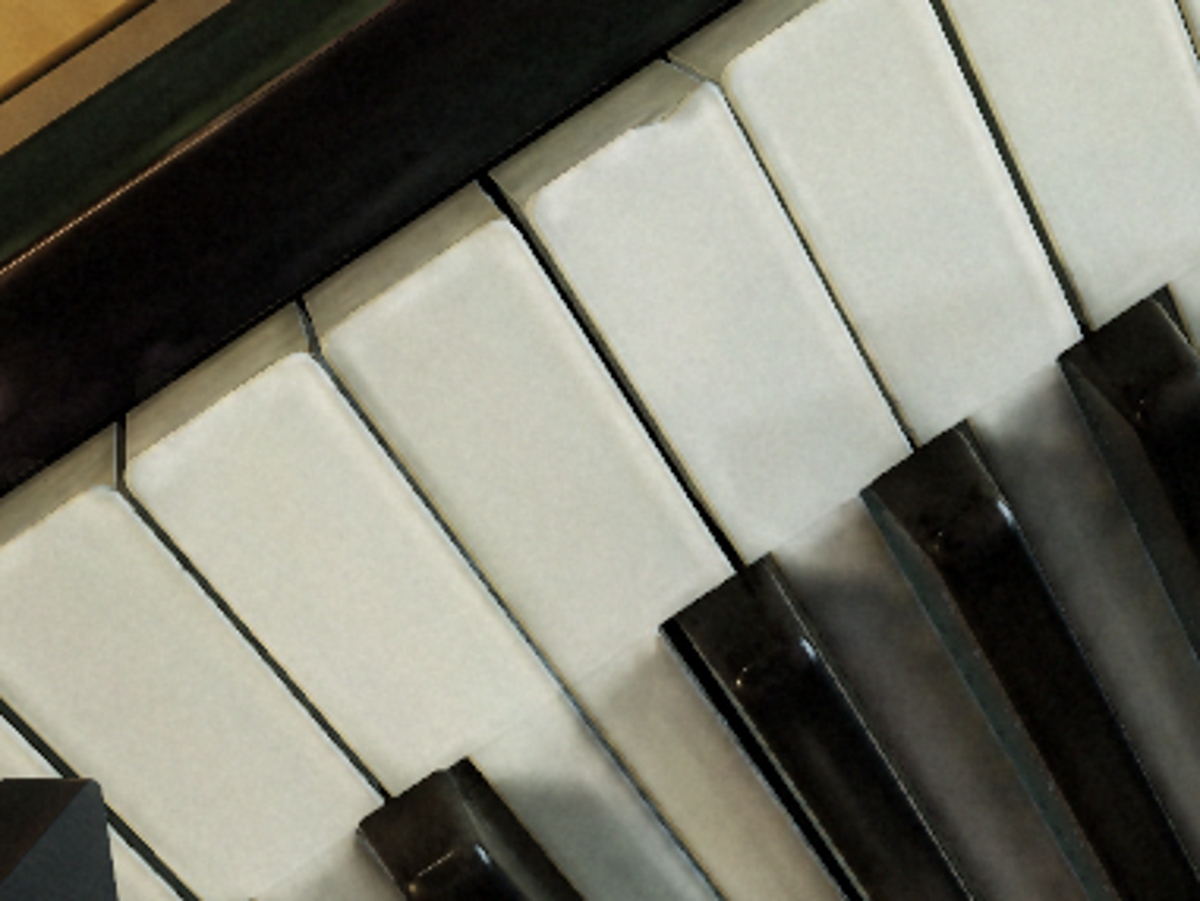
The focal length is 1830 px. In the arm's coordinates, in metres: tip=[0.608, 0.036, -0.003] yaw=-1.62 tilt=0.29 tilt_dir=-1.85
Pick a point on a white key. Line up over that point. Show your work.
White key: at (631, 187)
Going straight down, the gripper lands at: (560, 597)
Error right in the image ≈ 0.009 m
Error up in the image ≈ 0.043 m
Image right, in the arm's axes = (cos(yaw), sin(yaw)) = (cos(-1.62), sin(-1.62)) = (-0.049, -0.999)
Image up, in the arm's axes = (-sin(yaw), cos(yaw)) = (0.999, -0.049)
Move = error right * image right + error up * image up = 0.009 * (-0.049, -0.999) + 0.043 * (0.999, -0.049) = (0.043, -0.011) m
Target = tip + move = (0.608, 0.036) + (0.043, -0.011) = (0.651, 0.025) m
Length of the move = sqrt(0.043^2 + (-0.011)^2) = 0.044 m
Lined up already (within 0.02 m)? 0.044 >= 0.02, so no
